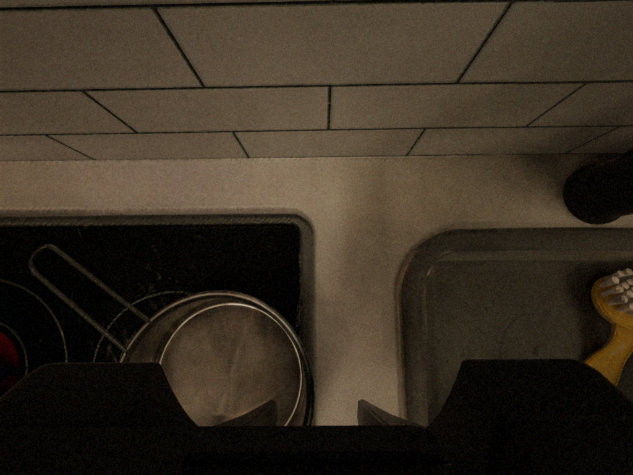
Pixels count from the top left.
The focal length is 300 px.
Q: I want to touch the surface at (628, 38). How should I move, in my own frame in mm? Count right and up and forward as positive.
A: (+99, +152, +8)
Q: In this image, how far are the gripper's fingertips from the pan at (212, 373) in mm?
A: 66
Q: Need the left-right offset of the surface at (165, 205) wrt the fingertips. In mm, please. Positive means right.
A: -95
